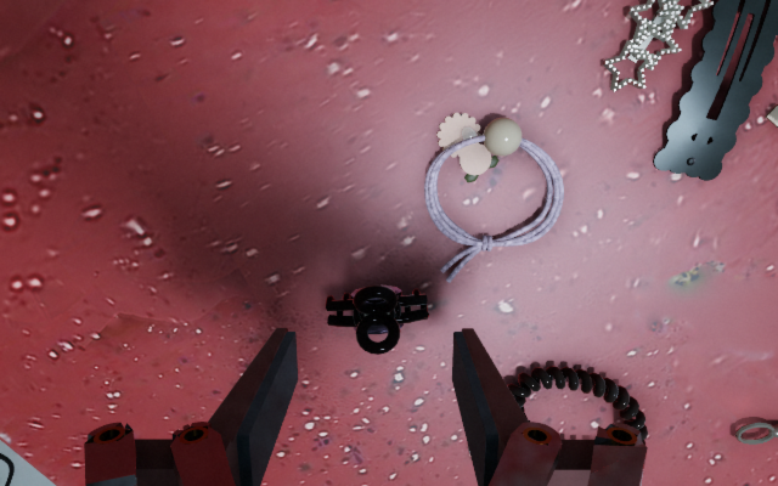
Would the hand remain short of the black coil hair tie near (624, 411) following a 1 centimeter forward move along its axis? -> Yes
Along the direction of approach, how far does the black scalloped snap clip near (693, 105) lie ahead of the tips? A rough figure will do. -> Approximately 3 centimeters
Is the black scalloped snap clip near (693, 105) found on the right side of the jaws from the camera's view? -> Yes
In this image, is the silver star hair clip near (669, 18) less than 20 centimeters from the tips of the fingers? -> Yes
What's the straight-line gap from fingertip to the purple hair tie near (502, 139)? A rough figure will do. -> Approximately 9 centimeters
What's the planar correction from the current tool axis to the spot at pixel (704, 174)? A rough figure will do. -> 13 centimeters to the right and 6 centimeters up
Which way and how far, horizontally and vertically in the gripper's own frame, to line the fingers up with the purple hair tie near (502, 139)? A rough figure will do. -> 5 centimeters to the right and 8 centimeters up
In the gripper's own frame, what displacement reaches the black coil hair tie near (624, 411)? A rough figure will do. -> 11 centimeters to the right, 4 centimeters down and 2 centimeters forward
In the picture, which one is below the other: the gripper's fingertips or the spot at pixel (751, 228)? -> The gripper's fingertips
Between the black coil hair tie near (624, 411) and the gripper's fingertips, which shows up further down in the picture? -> The black coil hair tie near (624, 411)
